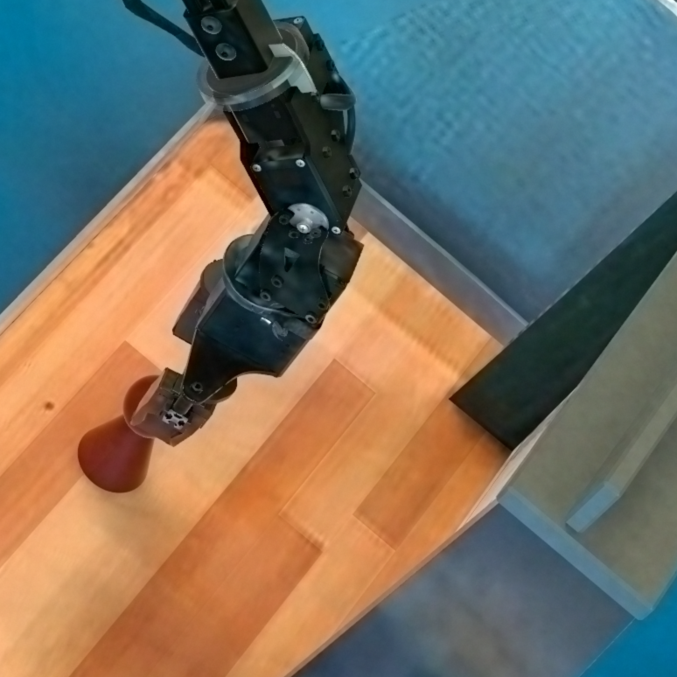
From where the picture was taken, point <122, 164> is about one hundred eighty-eight centimetres away.
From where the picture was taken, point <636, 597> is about one hundred seventeen centimetres away.
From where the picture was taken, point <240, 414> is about one hundred sixty centimetres away.
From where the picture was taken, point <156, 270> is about one hundred sixty-two centimetres away.
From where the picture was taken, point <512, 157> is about one hundred seventy-two centimetres away.
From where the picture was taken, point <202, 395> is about one hundred forty-one centimetres away.
